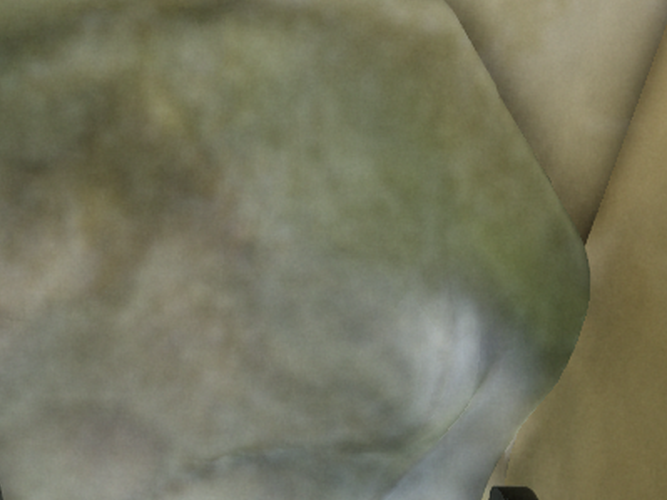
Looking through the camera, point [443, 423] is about thirteen centimetres away.
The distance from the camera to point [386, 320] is twelve centimetres.
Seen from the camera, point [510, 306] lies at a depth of fifteen centimetres.
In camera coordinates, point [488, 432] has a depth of sixteen centimetres.
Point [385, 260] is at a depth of twelve centimetres.
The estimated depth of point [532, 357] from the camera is fifteen centimetres.
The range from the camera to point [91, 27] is fourteen centimetres.
